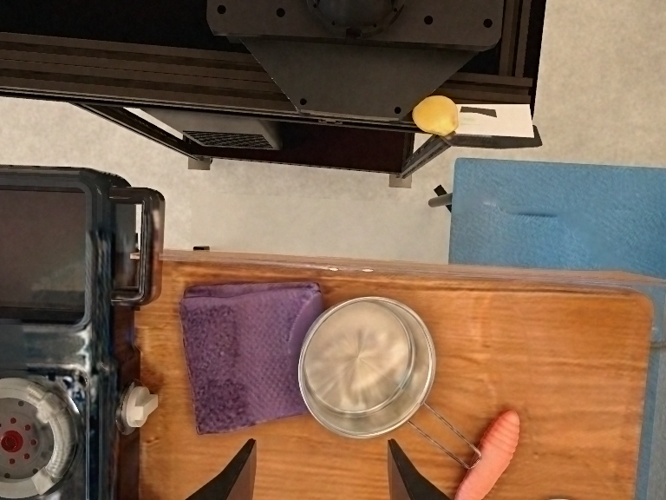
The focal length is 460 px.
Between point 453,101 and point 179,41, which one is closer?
point 453,101

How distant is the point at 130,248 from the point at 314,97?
17.4cm

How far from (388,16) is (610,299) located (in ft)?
0.85

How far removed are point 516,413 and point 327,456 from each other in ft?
0.48

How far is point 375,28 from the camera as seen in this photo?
302 mm

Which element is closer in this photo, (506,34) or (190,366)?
(190,366)

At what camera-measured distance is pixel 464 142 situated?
348 mm

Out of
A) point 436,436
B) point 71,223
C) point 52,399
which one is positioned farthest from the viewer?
point 436,436

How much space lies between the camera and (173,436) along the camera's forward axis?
35.4 cm

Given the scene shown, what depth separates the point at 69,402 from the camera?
1.023ft

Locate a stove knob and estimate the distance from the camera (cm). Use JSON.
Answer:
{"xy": [137, 412], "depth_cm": 32.2}

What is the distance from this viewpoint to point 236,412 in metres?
0.34

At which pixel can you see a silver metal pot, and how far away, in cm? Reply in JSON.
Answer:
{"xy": [388, 362], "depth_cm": 34.4}

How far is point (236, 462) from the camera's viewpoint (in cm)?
16.1

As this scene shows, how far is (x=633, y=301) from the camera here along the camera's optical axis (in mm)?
345

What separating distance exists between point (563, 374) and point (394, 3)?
0.29 m

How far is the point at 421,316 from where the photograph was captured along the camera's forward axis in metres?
0.35

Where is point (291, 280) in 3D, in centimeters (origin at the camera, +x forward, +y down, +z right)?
(34.7, 2.3, -3.1)

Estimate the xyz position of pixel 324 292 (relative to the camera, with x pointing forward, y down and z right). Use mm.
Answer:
(347, 32, -6)
